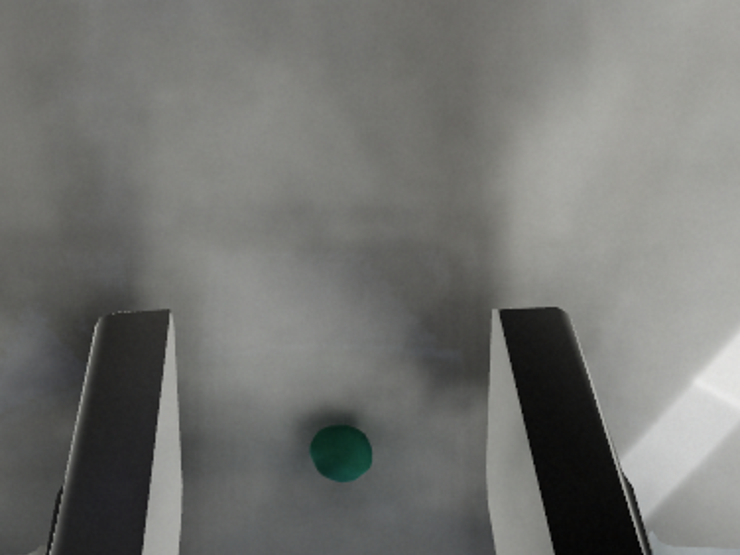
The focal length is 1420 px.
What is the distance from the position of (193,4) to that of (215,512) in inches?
2.13

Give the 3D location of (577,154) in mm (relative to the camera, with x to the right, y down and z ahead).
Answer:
(18, -11, 122)

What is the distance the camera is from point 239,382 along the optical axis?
0.440 ft

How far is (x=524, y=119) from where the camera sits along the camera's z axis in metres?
0.12

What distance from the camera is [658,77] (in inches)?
4.68

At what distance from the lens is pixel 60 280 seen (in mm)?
127

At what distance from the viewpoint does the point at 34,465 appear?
0.14 meters

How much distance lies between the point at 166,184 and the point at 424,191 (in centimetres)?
2.2

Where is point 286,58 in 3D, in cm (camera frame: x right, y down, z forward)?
(-0.7, -1.8, 11.6)

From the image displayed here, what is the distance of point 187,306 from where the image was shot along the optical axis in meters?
0.13

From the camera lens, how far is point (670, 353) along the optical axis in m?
0.13

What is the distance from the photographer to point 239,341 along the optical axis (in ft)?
0.43

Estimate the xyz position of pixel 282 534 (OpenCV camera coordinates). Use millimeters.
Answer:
(-9, 26, 145)

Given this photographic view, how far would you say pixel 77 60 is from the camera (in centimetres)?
11.6
